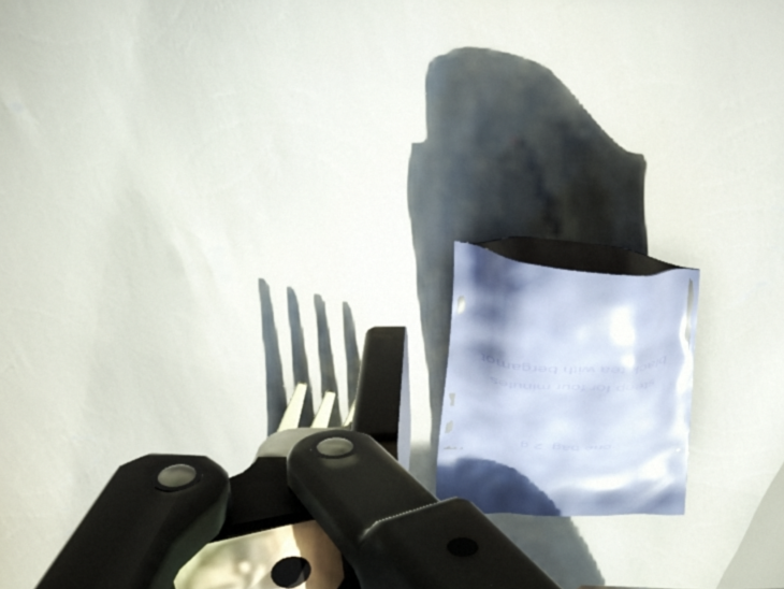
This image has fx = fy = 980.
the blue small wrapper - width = 5 cm
